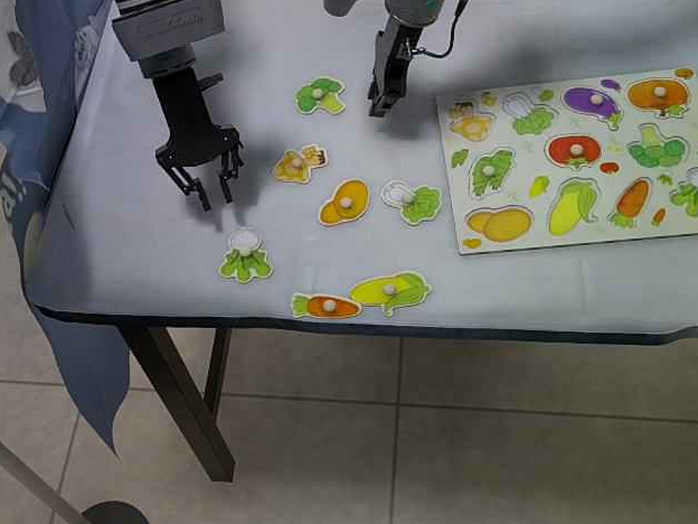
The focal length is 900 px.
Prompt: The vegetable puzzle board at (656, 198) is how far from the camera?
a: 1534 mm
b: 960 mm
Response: b

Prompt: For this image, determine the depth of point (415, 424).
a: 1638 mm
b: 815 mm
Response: a

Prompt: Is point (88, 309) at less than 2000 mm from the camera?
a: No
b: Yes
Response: b

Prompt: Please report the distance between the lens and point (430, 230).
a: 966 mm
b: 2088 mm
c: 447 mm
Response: a

